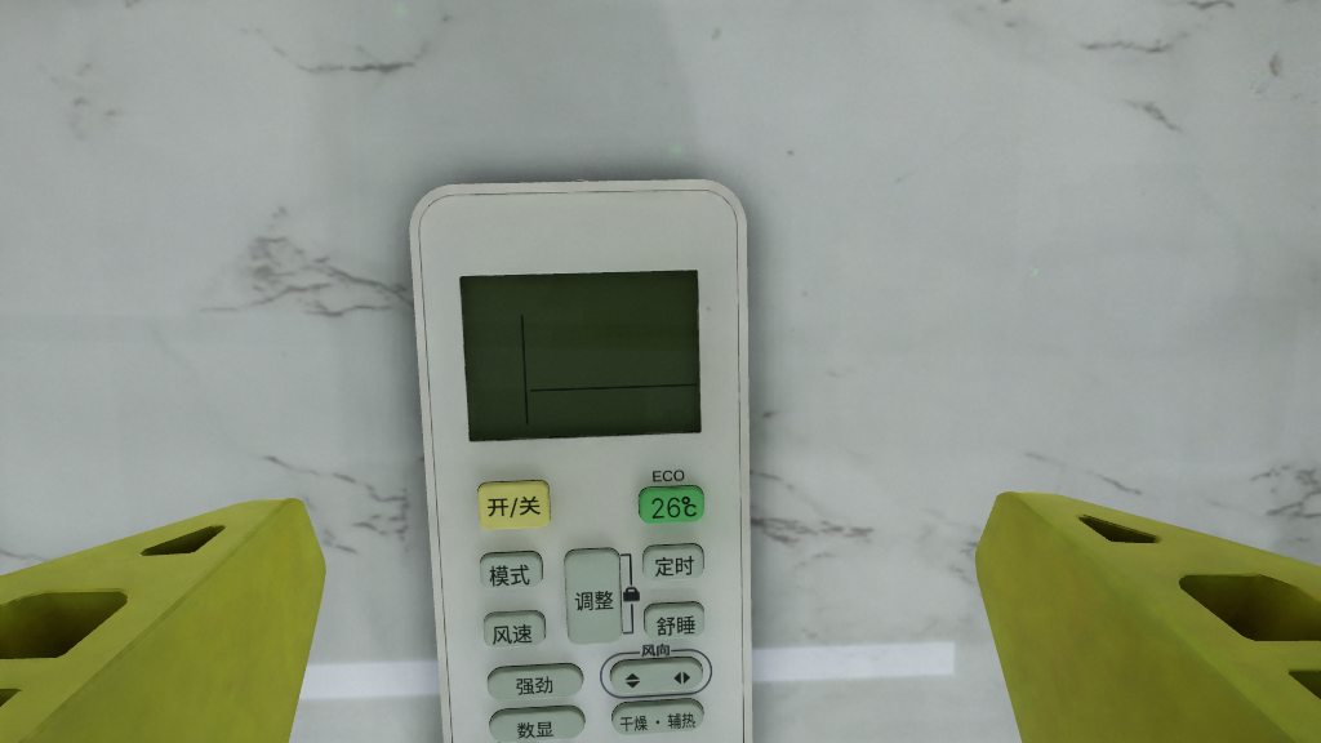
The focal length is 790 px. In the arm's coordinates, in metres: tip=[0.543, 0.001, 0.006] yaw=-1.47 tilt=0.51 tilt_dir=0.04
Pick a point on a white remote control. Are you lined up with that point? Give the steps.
White remote control: pixel (648, 548)
Going straight down, the gripper lands at: (644, 447)
Offset right in the image ≈ 0.000 m
Offset up in the image ≈ -0.017 m
Image right, in the arm's axes = (cos(yaw), sin(yaw)) = (cos(-1.47), sin(-1.47)) = (0.101, -0.995)
Image up, in the arm's axes = (-sin(yaw), cos(yaw)) = (0.995, 0.101)
Move = offset right × image right + offset up × image up = 0.000 × (0.101, -0.995) + (-0.017) × (0.995, 0.101) = (-0.017, -0.002) m
Goal = tip + move = (0.543, 0.001) + (-0.017, -0.002) = (0.526, -0.001) m
Length of the move = √((-0.017)² + (-0.002)²) = 0.017 m
Lined up (within 0.02 m)? 0.017 < 0.02, so yes
